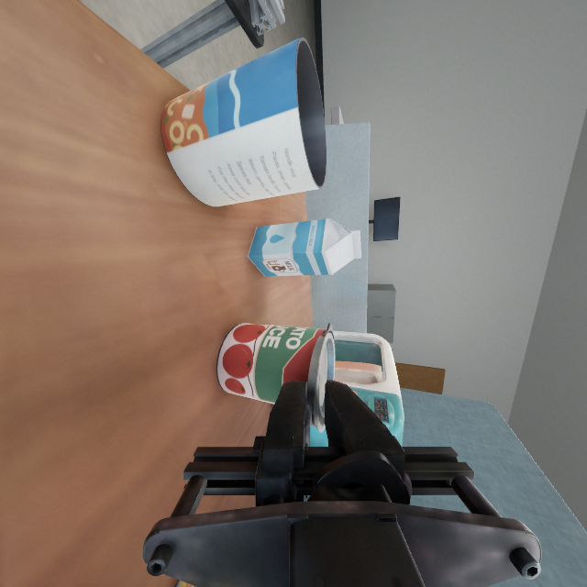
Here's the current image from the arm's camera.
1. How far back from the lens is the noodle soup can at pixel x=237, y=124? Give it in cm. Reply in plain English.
The range from the camera to the noodle soup can at pixel x=237, y=124 is 9.4 cm.
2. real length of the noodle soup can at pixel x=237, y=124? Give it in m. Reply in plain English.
Measured end to end, the noodle soup can at pixel x=237, y=124 is approximately 0.100 m.
